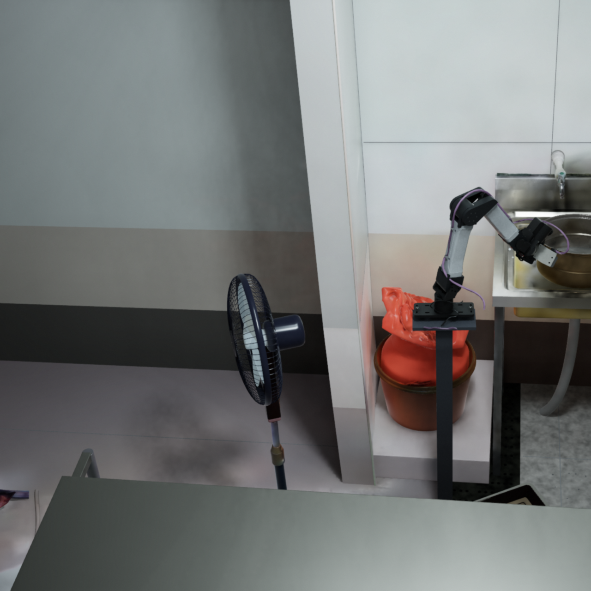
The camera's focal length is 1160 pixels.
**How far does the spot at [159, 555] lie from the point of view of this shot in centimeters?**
329 centimeters

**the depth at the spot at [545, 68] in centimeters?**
413 centimeters

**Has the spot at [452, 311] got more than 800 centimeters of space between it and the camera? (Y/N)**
N

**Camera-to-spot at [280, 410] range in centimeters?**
499 centimeters

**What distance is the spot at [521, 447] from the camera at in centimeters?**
469 centimeters

